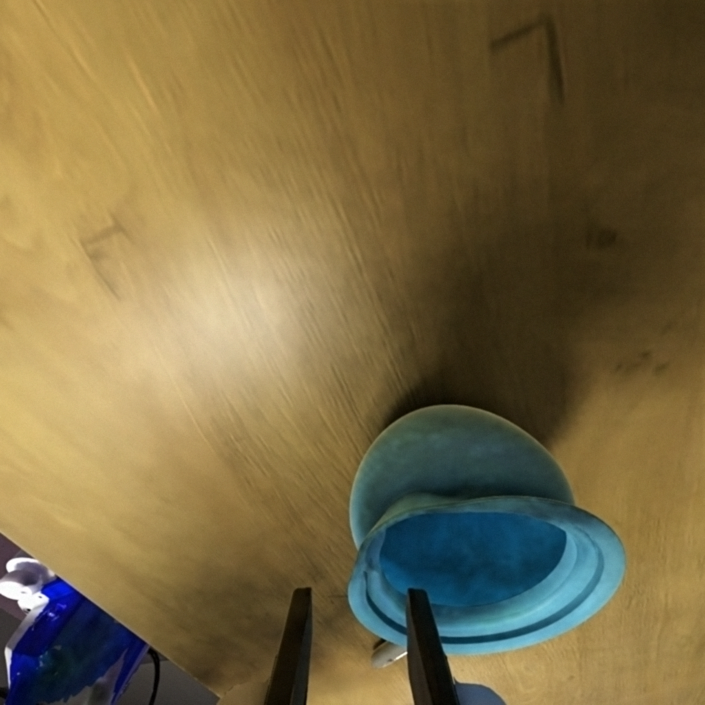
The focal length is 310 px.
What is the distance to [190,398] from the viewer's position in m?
0.170

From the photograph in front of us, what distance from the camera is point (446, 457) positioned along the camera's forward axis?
4.57 inches

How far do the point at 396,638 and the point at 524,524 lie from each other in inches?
3.32

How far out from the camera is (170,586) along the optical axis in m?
0.252

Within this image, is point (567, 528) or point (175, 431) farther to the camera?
point (175, 431)

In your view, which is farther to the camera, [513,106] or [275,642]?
[275,642]

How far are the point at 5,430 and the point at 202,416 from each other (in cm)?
11.8

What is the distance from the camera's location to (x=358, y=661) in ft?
1.015

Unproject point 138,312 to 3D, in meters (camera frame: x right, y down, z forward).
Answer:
(-0.103, -0.019, 0.149)

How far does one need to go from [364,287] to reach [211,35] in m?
0.101

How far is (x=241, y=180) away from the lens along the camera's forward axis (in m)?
0.124

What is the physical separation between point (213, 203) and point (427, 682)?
171 mm

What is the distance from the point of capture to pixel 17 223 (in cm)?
13.1

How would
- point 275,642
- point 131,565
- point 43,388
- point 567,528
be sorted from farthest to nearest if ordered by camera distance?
1. point 275,642
2. point 131,565
3. point 43,388
4. point 567,528

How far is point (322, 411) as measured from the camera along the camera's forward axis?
174mm

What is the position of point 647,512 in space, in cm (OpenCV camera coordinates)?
(20.0, 10.8, 20.9)

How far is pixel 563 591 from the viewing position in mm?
125
